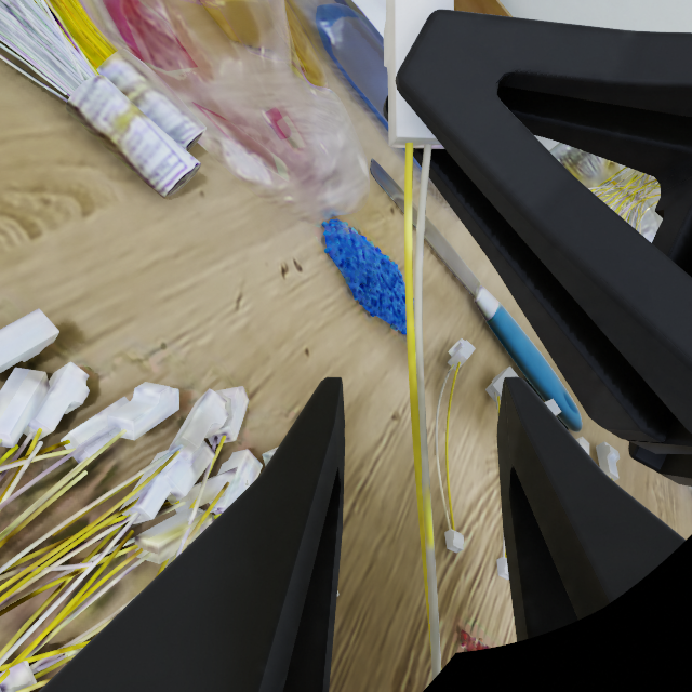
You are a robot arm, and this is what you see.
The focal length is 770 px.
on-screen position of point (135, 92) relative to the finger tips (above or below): above
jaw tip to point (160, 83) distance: 287 mm
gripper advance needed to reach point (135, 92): 250 mm
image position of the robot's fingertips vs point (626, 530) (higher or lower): higher
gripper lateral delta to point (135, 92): left 122 mm
